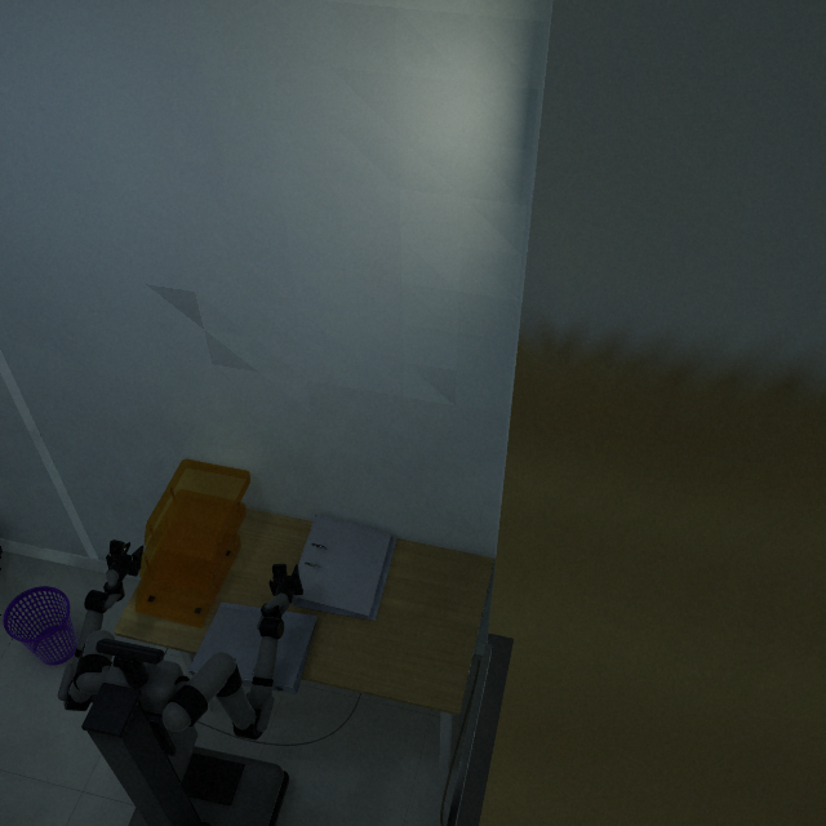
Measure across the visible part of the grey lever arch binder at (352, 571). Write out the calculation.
Actual span ≈ 31.0 cm
Edge pixels: (299, 558), (385, 580)
Span in pixels = √((385 − 299)² + (580 − 558)²) = 89 px
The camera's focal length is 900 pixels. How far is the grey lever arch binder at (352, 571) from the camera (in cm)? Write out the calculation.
Depth = focal length × actual span ÷ span in pixels = 900 × 31.0 ÷ 89 = 313.5 cm
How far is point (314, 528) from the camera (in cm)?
321.8
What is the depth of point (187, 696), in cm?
240.8
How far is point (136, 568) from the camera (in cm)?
289.5
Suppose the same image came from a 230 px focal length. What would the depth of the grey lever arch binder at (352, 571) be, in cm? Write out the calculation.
Depth = focal length × actual span ÷ span in pixels = 230 × 31.0 ÷ 89 = 80.1 cm
